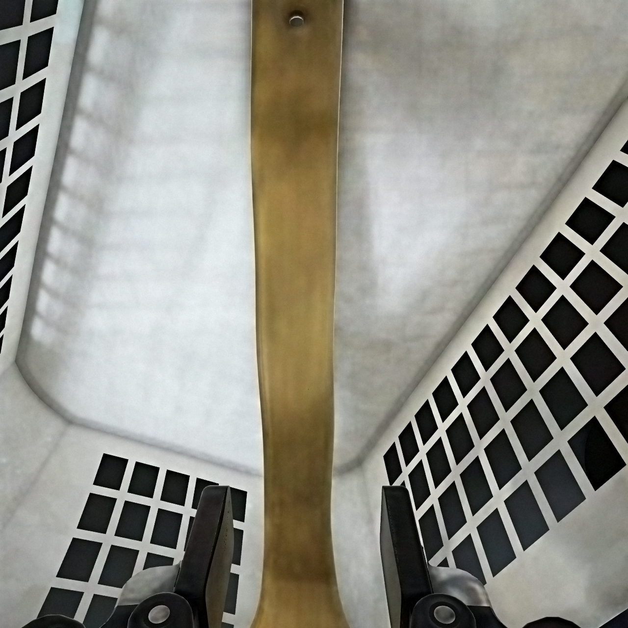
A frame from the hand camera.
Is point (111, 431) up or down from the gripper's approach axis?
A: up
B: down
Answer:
B
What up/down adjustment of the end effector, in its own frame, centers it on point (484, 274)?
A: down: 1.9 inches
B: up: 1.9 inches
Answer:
B
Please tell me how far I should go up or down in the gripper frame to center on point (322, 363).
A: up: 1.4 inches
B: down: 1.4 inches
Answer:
A
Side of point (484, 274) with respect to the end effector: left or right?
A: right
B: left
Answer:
A
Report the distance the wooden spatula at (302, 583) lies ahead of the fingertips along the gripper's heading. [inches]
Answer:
0.2 inches
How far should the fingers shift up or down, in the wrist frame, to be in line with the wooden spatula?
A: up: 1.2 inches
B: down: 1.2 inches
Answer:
B
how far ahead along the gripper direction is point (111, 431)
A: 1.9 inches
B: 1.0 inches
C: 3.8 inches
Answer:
C
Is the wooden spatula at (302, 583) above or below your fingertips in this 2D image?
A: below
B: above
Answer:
A
